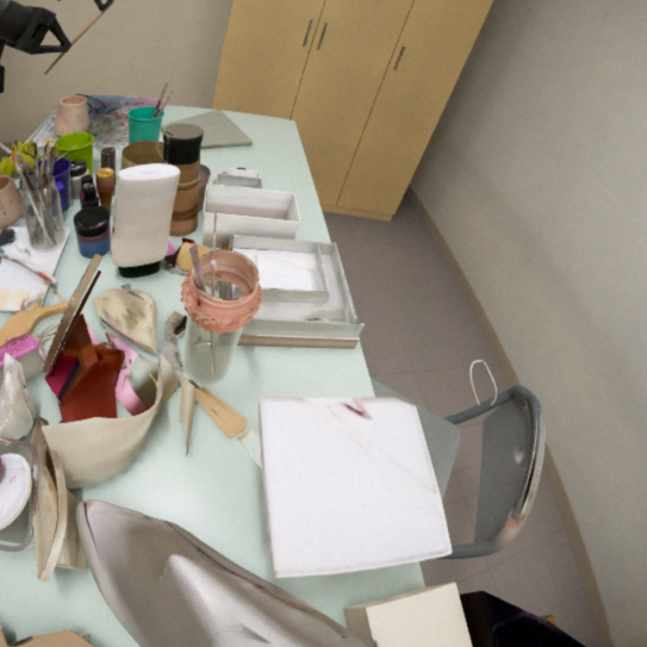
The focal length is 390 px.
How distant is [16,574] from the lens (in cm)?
27.6

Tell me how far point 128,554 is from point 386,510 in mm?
244

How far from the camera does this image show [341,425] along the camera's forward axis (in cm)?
38.3

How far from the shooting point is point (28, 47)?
33.5cm

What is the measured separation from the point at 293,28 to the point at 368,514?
1879 millimetres

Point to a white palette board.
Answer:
[2, 275]

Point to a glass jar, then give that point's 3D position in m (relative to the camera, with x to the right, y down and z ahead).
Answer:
(206,365), at (-0.145, 0.052, 0.474)

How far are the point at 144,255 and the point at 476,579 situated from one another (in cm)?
143.2

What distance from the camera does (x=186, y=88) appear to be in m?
2.007

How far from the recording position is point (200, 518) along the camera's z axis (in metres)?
0.398

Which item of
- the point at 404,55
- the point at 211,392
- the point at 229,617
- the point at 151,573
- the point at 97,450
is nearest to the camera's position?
the point at 229,617

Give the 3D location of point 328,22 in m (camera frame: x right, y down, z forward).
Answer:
(0.017, -1.372, 1.431)

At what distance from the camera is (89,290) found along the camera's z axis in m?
0.361

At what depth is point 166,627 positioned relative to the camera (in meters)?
0.248

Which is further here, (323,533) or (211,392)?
(211,392)

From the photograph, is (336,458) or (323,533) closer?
(323,533)

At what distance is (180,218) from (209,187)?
3.40 inches

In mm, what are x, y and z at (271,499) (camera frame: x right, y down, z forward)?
(-45, 152, 314)

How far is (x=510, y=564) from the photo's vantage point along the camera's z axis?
1195 millimetres
